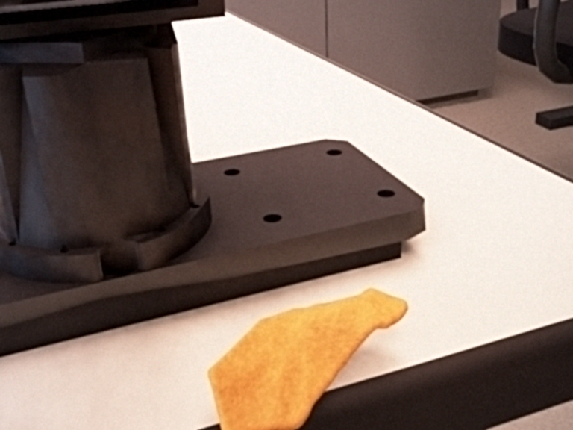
From the viewpoint of this photo, the flat orange scrap at pixel (x=250, y=387) is 18.6 cm away.
In this image, the depth of the point at (x=112, y=113) is roughly 20.2 cm.
The distance separating the flat orange scrap at pixel (x=250, y=387) and the point at (x=318, y=251) is roughly 6.2 cm.
The camera's distance to the point at (x=335, y=121) is greater than its distance to the point at (x=318, y=251) by 13.3 cm.
In camera coordinates, the point at (x=128, y=84) has a depth of 20.0 cm.
Seen from the camera, of the point at (x=451, y=129) and the point at (x=287, y=360) the further one is the point at (x=451, y=129).
A straight line from the point at (x=451, y=129) to the point at (x=112, y=113) would be 19.4 cm long.
